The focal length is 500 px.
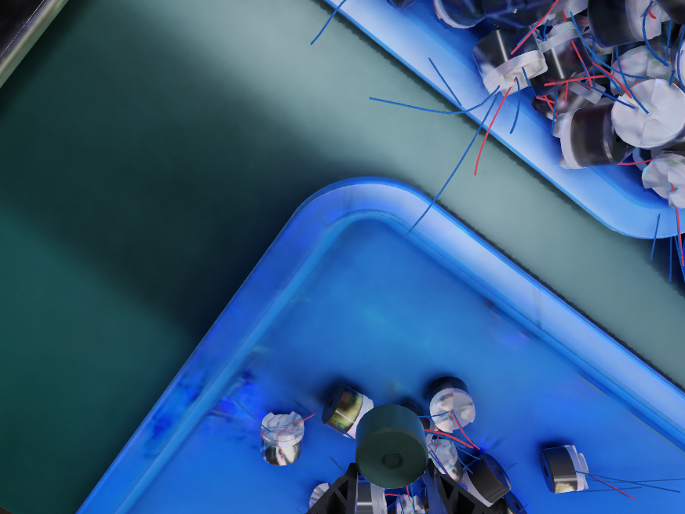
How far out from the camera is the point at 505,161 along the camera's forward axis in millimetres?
208

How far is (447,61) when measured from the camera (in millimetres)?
168

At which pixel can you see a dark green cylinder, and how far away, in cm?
(398, 444), 13.2 cm

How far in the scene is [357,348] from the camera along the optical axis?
0.234 metres

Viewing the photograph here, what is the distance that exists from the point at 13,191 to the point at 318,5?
152mm

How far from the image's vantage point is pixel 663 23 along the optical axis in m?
0.151

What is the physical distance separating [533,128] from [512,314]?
8.0 cm

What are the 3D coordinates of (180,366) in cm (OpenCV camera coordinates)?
(-7.7, 5.2, 24.4)

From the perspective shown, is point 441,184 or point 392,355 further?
point 392,355

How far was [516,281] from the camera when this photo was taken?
0.627ft

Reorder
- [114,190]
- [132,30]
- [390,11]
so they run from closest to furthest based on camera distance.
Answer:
1. [390,11]
2. [132,30]
3. [114,190]

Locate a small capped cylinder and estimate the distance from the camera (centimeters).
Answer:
[276,439], 22.8 centimeters

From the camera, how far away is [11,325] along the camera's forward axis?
0.789 feet

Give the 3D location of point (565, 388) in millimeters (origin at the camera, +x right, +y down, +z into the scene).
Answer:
(106, 63, 237)

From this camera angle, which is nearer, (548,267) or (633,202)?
(633,202)

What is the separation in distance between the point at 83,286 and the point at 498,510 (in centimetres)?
22.2

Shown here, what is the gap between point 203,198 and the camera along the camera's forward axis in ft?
0.715

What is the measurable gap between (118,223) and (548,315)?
185 millimetres

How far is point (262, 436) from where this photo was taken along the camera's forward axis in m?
0.233
